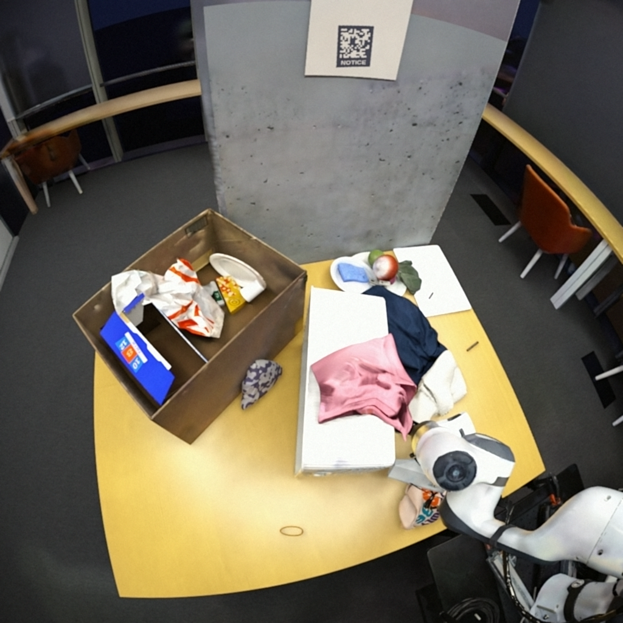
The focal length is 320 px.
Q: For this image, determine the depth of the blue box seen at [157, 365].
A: 0.598 meters.
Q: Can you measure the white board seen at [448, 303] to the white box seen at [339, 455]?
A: 0.724 meters.
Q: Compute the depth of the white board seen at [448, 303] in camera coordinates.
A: 1.032 meters.
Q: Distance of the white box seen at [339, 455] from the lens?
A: 0.505 meters.
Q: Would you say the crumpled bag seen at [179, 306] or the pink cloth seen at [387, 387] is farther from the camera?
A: The crumpled bag.
